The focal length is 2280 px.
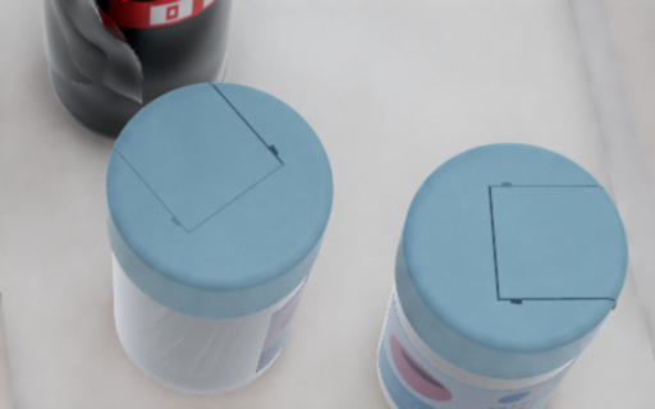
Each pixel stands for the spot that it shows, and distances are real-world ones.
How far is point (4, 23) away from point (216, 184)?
0.125m

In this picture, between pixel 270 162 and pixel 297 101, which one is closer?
pixel 270 162

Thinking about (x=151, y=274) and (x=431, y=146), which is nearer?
(x=151, y=274)

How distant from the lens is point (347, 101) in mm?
592

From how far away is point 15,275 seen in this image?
0.564 metres

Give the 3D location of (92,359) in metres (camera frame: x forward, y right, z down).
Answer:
(0.557, -0.057, 0.038)

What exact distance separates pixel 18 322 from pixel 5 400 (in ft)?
0.070

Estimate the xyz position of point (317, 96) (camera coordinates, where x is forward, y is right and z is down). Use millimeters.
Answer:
(592, -2, -28)

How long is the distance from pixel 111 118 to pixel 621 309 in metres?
0.137

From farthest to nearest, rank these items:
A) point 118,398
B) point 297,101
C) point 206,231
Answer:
point 297,101 > point 118,398 > point 206,231

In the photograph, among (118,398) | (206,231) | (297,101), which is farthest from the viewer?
(297,101)

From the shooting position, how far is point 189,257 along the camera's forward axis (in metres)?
0.484

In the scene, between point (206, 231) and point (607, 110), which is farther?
point (607, 110)

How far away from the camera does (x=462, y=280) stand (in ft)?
1.600

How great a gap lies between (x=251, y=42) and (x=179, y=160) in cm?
10.9

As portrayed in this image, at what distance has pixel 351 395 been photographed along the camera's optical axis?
22.04 inches

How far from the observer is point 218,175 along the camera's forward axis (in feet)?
1.614

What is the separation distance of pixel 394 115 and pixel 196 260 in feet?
0.401

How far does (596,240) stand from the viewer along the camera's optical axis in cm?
49.4

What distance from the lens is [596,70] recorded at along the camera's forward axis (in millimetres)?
599

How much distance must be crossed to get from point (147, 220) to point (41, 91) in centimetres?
11.0

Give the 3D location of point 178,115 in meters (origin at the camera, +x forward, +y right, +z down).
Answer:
(0.497, -0.032, -0.019)

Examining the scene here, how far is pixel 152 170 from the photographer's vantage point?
19.33 inches
